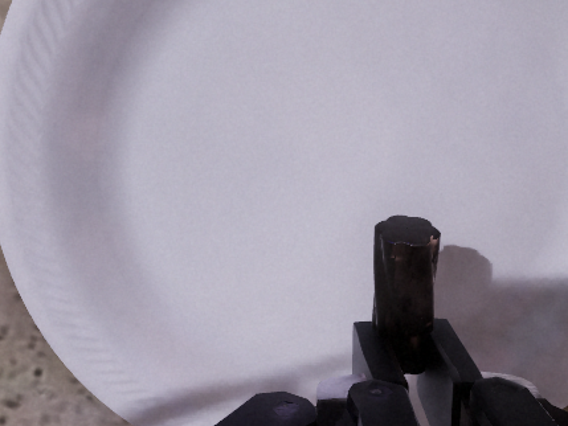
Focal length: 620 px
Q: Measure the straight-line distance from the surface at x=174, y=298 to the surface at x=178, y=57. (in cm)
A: Around 8.1cm, point to point.
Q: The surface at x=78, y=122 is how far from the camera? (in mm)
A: Its depth is about 182mm.
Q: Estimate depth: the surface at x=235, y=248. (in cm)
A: Somewhere near 20.9cm.
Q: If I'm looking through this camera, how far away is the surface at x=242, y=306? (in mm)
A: Looks like 215mm.
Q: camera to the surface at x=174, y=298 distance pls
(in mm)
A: The surface at x=174, y=298 sits about 213mm away.
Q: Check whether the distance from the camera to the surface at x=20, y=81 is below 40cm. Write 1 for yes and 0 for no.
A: 1
